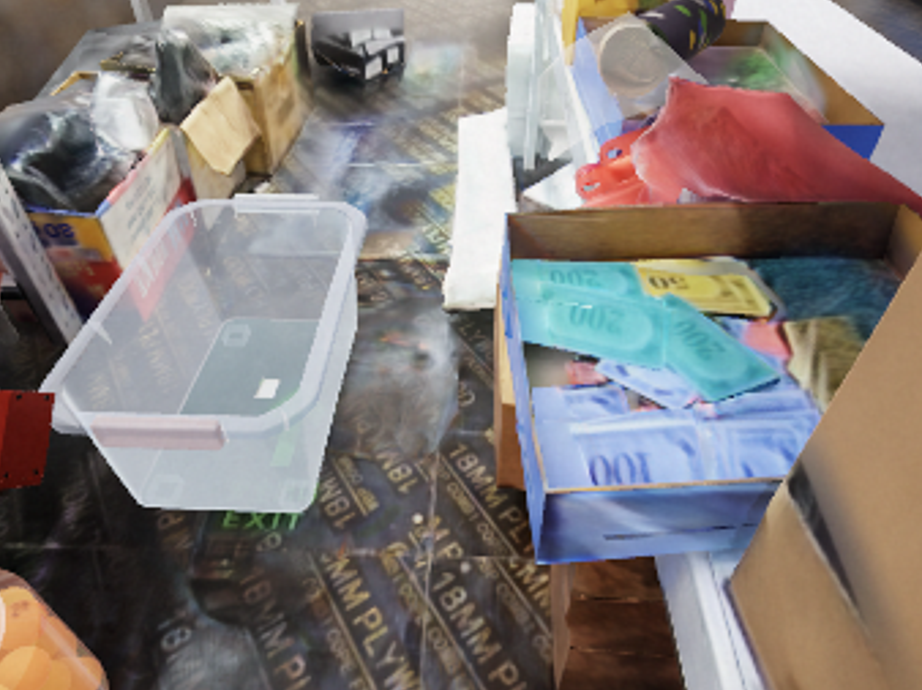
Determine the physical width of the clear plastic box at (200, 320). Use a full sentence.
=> Width-wise, the clear plastic box at (200, 320) comes in at 0.314 m.
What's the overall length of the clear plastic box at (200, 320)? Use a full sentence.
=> The physical length of the clear plastic box at (200, 320) comes to roughly 0.452 m.
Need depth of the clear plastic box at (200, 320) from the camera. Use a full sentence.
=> The distance from the camera to the clear plastic box at (200, 320) comes out to 0.985 m.
